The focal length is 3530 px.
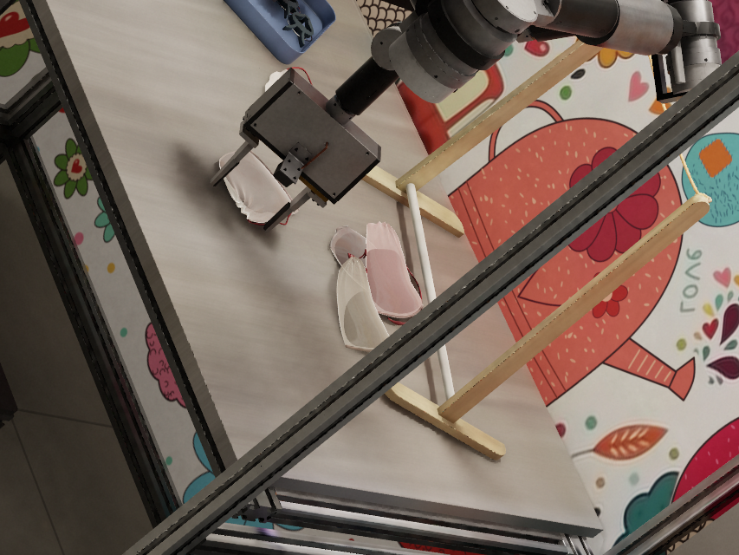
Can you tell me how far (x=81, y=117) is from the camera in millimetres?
4267

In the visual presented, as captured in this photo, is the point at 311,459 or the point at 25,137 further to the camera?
the point at 25,137

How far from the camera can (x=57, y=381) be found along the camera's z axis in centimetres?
527.1

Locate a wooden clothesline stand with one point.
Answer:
(447,421)

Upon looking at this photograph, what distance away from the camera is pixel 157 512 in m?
4.977

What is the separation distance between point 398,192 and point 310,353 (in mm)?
463

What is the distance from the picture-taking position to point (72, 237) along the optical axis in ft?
17.248

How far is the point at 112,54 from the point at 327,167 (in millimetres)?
310

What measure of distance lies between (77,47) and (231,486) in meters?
0.689

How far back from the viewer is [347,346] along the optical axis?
4360 mm

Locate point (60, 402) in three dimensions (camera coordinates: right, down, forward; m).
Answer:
(-0.459, 0.186, 5.242)

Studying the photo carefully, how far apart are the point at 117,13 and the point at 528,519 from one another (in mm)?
821

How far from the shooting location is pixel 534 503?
4471 mm

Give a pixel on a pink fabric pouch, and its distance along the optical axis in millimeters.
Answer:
(402,295), 4498 millimeters

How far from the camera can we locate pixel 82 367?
5.344 meters

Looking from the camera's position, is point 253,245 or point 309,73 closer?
point 253,245

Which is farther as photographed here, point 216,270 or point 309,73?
point 309,73

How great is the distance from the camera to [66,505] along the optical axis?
509.5cm

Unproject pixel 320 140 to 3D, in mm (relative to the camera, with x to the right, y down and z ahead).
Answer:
(-60, -167, 4297)
